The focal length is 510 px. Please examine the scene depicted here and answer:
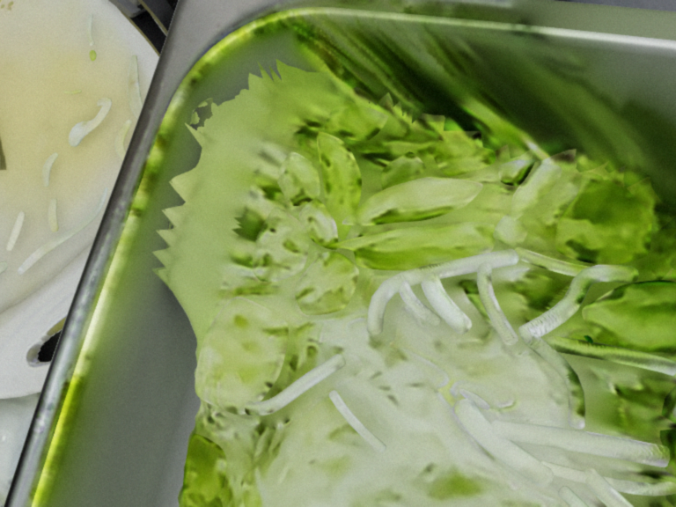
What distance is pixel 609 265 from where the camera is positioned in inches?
9.64

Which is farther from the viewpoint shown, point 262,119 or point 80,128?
point 80,128

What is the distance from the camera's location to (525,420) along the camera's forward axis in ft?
0.676

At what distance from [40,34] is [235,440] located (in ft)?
1.012

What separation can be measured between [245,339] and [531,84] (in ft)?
0.531

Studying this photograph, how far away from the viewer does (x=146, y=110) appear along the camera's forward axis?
20.9 centimetres

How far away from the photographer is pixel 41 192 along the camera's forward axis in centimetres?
31.4

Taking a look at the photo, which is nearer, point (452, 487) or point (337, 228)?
point (452, 487)

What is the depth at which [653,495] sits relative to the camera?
0.693ft

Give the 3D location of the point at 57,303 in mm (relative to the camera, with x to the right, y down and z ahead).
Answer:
(-159, 28, 277)

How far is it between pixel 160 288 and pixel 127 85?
0.165 meters

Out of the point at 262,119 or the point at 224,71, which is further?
the point at 262,119

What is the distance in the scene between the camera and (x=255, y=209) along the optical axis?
23.9 cm

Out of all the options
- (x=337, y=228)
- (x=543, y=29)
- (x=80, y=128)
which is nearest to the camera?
(x=543, y=29)

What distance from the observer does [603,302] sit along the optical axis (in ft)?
0.797

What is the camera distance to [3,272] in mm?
305

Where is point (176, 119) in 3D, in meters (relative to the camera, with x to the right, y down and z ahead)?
(-0.068, -0.056, 0.209)

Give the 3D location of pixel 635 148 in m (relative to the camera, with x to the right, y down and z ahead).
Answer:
(0.130, -0.046, 0.236)

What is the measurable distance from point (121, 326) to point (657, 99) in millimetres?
230

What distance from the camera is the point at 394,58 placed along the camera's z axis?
0.222 m

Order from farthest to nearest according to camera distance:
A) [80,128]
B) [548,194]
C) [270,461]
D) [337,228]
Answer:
[80,128] > [548,194] > [337,228] > [270,461]

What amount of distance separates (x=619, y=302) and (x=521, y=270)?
0.141 ft

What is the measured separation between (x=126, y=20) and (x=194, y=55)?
163mm
